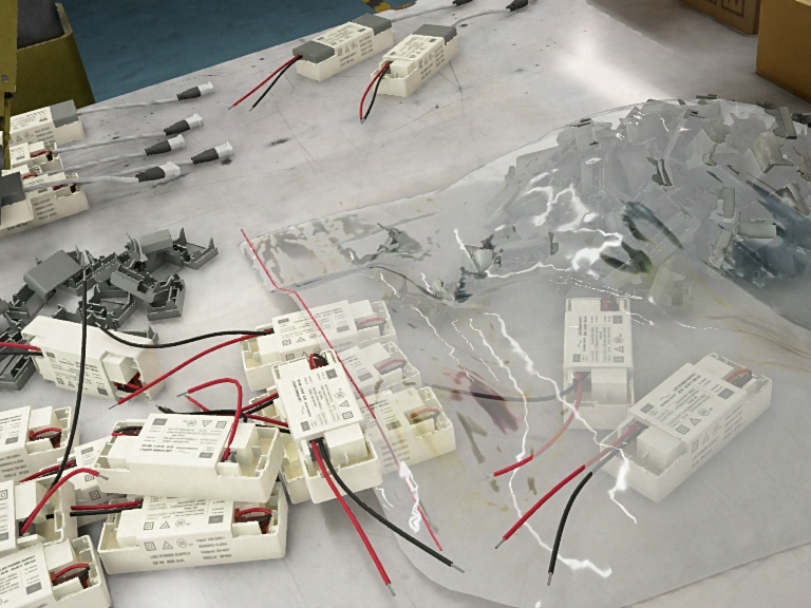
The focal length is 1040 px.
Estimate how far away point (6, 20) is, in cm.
75.1
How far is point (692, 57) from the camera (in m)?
0.970
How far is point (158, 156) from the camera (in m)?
1.001
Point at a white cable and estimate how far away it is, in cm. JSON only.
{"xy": [175, 143], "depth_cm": 100.1}
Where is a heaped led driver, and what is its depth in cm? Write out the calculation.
Position in the image: (165, 542)
Edge pixels: (101, 535), (287, 519)
Size in the image = √((287 − 101)² + (535 − 519)²) = 187 px
Real size ≈ 10.8 cm
Distance = focal length × real size / size in the image = 1040 × 10.8 / 187 = 60.1 cm
